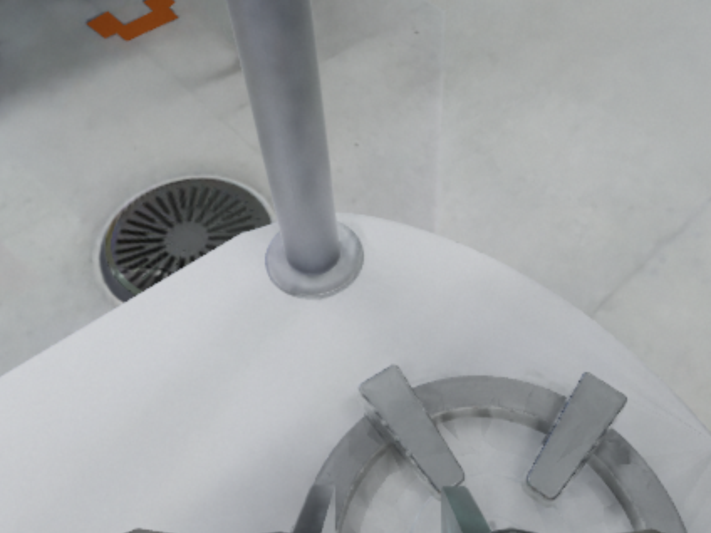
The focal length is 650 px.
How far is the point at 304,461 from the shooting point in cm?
24.5

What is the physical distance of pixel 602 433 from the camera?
0.724 feet

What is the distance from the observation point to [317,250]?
10.79 inches

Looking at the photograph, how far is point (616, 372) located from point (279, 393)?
0.447 feet

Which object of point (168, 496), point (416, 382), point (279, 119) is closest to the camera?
point (279, 119)

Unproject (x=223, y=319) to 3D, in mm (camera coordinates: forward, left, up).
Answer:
(282, 56, -23)

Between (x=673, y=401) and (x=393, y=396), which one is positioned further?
(x=673, y=401)

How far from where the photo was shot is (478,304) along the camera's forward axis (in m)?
0.281

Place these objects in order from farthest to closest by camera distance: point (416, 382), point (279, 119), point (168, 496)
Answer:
point (416, 382) > point (168, 496) > point (279, 119)

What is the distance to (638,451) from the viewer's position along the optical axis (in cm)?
24.2

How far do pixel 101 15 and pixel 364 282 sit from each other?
1.113 meters

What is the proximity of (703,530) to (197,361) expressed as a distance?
7.85 inches

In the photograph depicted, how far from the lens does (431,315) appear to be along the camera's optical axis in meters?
0.279

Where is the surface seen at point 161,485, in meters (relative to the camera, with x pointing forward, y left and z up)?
(0.242, 0.071, -0.080)

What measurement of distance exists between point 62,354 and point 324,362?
0.359 ft

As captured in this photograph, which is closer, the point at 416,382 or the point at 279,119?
the point at 279,119

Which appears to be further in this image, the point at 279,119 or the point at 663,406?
the point at 663,406

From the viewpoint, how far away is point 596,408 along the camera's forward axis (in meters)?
0.225

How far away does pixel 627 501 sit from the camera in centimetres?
22.4

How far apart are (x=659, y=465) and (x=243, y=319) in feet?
0.570

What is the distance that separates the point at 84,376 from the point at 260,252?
9.0 cm

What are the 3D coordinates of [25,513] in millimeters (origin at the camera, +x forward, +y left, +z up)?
(239, 118, -88)

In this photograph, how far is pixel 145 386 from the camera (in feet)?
0.870
